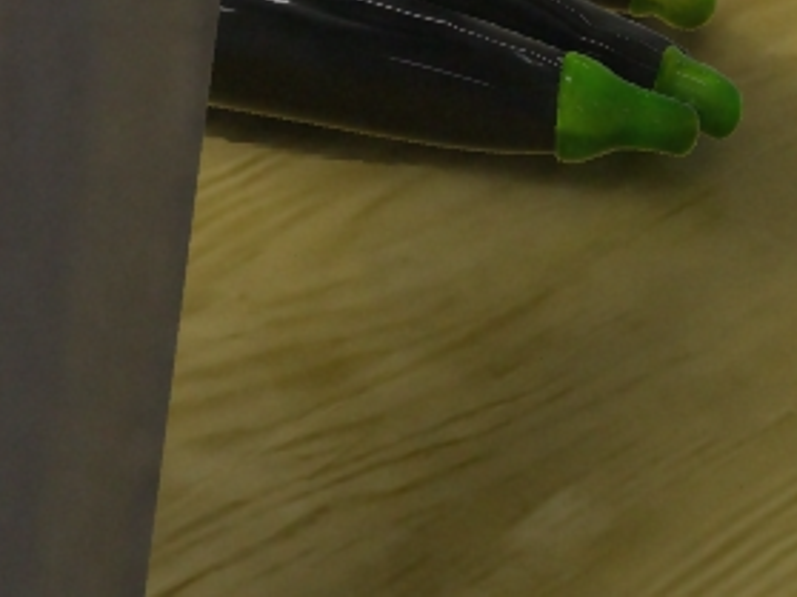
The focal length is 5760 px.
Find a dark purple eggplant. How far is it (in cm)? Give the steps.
Location: (349, 58)
Edge pixels: (444, 144), (467, 14)
Size in pixels = √((467 − 444)² + (144 − 14)²) = 132 px
True size ≈ 3.4 cm
Depth = focal length × true size ÷ size in pixels = 5760 × 3.4 ÷ 132 = 148.4 cm
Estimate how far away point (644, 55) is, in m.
1.48
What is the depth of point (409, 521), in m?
1.31
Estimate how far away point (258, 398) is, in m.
1.35
